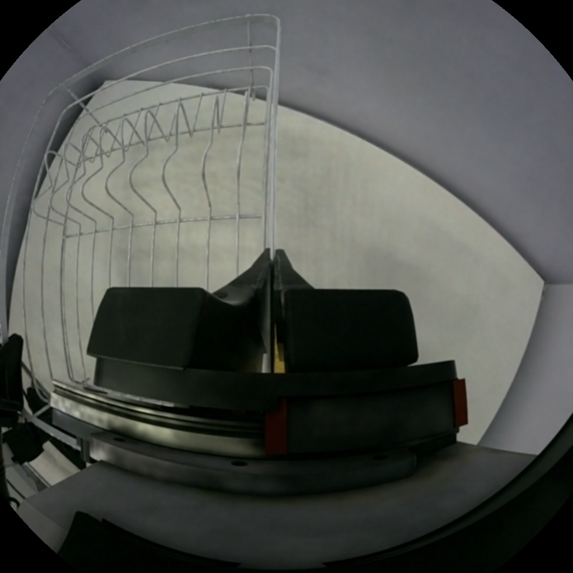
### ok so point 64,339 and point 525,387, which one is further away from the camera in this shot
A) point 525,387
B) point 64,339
A

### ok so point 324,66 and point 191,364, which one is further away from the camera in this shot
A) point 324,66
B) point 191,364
A

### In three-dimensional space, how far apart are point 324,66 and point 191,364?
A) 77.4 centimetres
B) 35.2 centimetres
B

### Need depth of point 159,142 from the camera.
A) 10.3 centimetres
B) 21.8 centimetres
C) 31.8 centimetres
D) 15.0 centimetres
C

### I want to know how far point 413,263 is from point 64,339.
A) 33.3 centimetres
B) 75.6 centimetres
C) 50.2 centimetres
C

